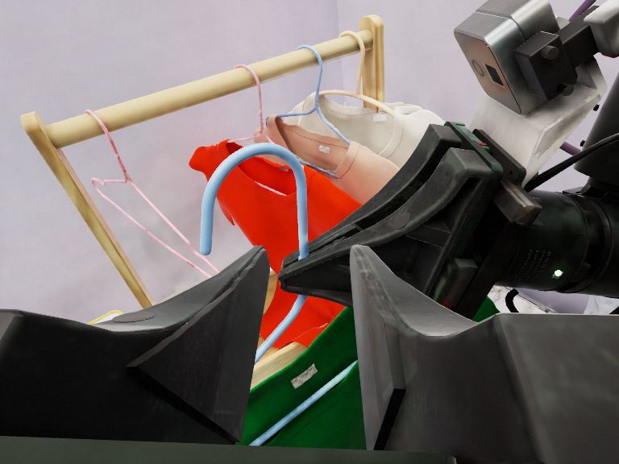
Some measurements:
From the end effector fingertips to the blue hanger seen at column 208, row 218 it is 5 centimeters.
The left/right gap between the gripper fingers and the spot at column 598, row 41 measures 10 centimeters right.
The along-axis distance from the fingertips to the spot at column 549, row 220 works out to 3 centimeters.
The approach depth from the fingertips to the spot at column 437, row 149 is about 6 centimeters.
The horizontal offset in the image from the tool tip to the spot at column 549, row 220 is 12 centimeters right.
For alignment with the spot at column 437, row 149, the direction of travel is right.
